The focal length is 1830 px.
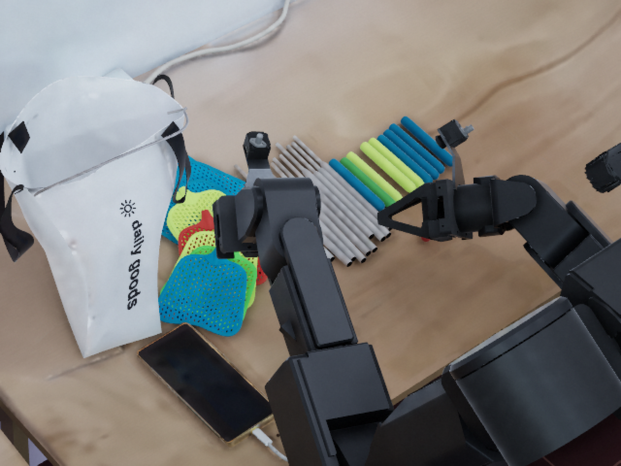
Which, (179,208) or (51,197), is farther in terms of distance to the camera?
(179,208)

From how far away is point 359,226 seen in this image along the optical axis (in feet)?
7.621

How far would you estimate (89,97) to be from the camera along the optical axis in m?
2.125

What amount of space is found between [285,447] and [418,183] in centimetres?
57.0

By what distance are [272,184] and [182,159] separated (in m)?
0.137

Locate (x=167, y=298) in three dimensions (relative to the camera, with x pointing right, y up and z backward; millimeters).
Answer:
(-173, -79, -2216)

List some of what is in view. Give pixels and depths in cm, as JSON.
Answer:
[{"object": "grey rod", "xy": [335, 173], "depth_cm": 238.1}, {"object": "green handle grip", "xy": [354, 169], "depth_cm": 238.3}, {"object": "yellow grip", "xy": [380, 182], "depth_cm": 237.1}, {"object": "white tote bag", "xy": [81, 214], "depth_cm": 200.4}, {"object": "black smartphone", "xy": [245, 411], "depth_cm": 211.1}]

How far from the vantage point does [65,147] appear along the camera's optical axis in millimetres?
2172

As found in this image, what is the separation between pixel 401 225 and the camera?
2184 mm

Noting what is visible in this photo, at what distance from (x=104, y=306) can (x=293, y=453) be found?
1.109ft

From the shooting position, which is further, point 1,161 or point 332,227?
point 332,227

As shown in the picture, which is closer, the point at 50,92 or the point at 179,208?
the point at 50,92

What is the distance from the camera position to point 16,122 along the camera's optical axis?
2045 millimetres

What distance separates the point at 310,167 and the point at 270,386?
20.54 inches

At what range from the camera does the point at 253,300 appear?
223.1 centimetres

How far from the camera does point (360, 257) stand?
7.500 feet

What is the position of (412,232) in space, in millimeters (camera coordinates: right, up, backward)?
(121, 1, -2172)

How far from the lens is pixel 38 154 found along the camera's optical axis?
2156 millimetres
